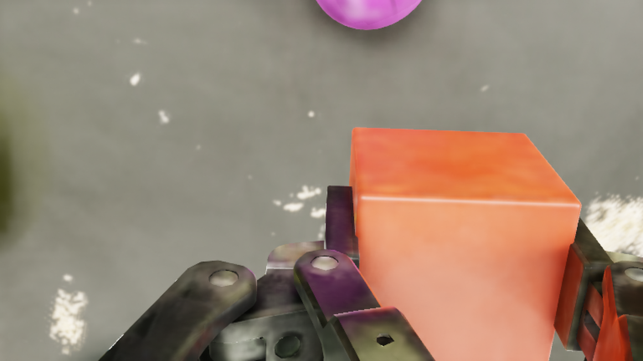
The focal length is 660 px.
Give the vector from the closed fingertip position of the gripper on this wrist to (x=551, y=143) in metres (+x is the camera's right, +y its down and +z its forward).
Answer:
(0.055, -0.024, 0.074)

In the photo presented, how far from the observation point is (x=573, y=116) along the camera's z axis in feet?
0.791

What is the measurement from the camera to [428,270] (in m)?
0.143

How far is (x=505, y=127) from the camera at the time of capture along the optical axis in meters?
0.243

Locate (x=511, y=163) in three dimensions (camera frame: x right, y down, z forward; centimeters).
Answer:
(4.5, -0.4, 15.5)

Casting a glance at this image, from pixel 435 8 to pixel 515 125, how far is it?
53 mm

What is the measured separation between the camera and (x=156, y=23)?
226mm

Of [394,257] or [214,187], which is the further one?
[214,187]

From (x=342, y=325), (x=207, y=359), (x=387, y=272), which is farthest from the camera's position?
(x=387, y=272)

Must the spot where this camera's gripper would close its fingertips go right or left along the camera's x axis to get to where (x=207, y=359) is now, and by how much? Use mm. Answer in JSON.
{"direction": "left", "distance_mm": 52}

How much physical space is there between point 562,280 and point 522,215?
0.063ft

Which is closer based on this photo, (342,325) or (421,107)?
(342,325)

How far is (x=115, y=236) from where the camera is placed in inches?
10.24

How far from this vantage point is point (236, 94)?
0.237m

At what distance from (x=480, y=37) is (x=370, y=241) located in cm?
11.8

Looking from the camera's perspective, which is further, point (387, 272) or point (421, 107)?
point (421, 107)

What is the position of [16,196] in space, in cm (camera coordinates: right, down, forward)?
(-11.7, 0.6, 25.3)

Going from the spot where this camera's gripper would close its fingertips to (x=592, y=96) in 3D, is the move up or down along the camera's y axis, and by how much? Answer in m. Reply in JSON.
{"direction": "up", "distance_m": 0.041}

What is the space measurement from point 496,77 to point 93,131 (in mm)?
148

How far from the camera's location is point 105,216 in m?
0.256

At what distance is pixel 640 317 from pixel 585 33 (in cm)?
15.1

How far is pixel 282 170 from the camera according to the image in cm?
24.9

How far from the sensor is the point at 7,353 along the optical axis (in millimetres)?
283

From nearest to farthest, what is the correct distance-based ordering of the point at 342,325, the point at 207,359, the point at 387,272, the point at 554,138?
the point at 342,325
the point at 207,359
the point at 387,272
the point at 554,138

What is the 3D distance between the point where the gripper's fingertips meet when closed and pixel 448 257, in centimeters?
3.1

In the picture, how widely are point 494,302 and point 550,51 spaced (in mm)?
120

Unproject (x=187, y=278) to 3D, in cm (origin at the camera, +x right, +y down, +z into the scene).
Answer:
(-2.4, 1.8, 11.8)
